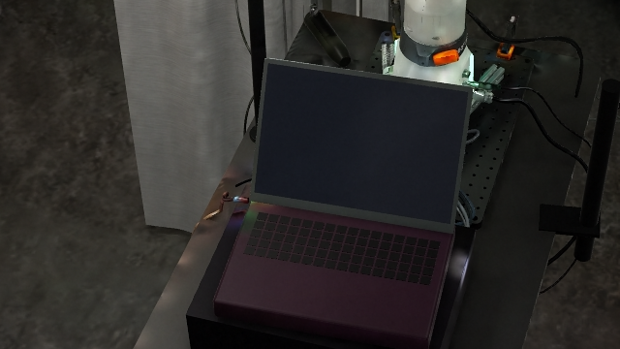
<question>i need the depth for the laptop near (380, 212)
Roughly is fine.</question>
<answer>Approximately 8 feet.</answer>
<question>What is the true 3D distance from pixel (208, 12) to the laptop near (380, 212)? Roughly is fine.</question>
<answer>Approximately 3 feet.</answer>
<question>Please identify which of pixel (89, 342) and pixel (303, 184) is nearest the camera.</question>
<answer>Closer: pixel (303, 184)</answer>
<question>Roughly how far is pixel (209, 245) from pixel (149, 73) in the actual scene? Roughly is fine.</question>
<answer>Best guess: 3 feet.</answer>
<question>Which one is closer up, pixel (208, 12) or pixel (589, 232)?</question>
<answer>Pixel (589, 232) is nearer the lens.</answer>
